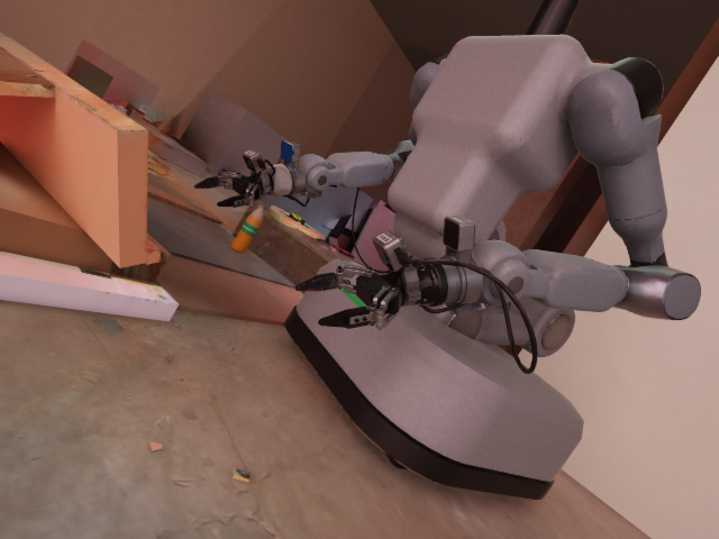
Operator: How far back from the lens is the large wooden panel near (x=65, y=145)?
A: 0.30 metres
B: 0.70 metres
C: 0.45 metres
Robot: B: 0.70 metres
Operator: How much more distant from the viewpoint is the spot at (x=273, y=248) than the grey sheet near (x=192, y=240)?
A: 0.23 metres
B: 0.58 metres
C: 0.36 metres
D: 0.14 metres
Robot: C: 0.36 metres
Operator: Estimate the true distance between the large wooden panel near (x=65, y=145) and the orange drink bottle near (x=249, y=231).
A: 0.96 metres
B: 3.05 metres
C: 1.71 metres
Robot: A: 0.96 metres
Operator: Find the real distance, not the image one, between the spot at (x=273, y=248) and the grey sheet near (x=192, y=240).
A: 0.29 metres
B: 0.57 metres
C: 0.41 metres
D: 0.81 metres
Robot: C: 0.41 metres
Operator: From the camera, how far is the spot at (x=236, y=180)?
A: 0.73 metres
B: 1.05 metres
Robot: B: 1.05 metres
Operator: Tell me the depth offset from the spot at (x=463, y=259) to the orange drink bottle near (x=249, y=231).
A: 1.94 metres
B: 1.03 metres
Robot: B: 1.03 metres
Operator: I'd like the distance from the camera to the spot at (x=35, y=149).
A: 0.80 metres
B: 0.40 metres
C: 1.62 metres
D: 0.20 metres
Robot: A: 0.80 metres
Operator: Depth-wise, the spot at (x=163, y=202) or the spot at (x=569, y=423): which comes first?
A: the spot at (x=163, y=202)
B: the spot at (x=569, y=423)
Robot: B: the spot at (x=569, y=423)
